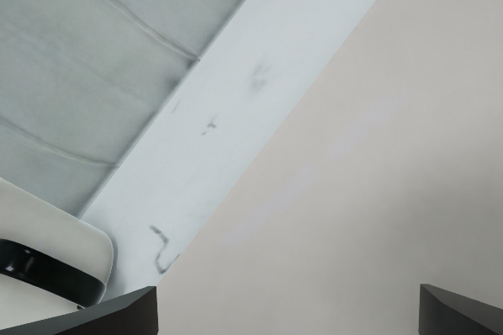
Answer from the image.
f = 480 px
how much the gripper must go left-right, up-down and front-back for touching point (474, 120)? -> 5.7cm right, then 3.4cm up, then 6.7cm forward
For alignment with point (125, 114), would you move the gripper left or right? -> left
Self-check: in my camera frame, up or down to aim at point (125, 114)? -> up
